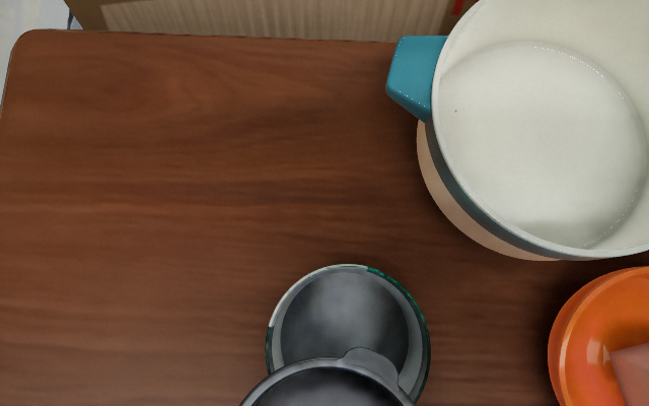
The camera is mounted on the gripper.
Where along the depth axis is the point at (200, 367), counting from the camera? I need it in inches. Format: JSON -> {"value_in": 9.4}
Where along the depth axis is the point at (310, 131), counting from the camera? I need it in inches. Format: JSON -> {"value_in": 10.3}
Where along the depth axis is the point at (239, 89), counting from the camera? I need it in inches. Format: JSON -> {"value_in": 10.5}
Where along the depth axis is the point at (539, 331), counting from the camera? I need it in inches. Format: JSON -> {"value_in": 9.4}
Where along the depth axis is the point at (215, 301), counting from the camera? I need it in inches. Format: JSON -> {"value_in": 9.6}
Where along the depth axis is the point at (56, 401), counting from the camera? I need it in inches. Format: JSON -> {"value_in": 9.3}
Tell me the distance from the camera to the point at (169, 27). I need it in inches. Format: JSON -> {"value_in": 12.2}
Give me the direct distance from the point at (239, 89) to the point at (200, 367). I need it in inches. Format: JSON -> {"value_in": 5.8}
